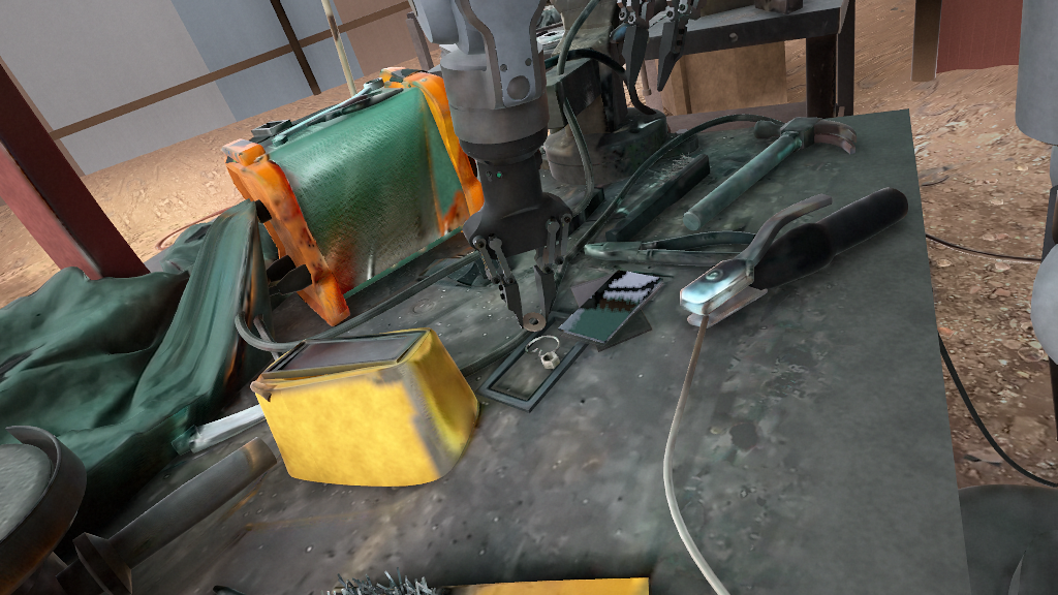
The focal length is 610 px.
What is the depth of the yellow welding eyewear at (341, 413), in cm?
48.6
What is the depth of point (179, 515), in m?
0.44
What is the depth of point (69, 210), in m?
0.67
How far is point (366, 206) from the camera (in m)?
0.69
